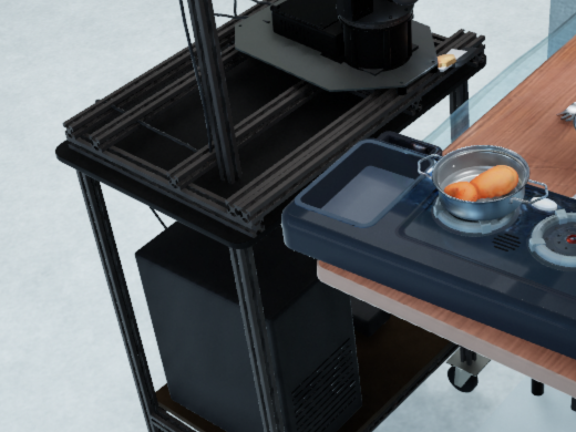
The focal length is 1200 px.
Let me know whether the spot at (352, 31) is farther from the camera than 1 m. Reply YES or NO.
YES
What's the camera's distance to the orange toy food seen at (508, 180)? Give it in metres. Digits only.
1.24
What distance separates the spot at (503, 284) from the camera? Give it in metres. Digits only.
1.16
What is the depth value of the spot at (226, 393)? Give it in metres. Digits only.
1.74
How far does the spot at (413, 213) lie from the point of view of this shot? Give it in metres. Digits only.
1.27
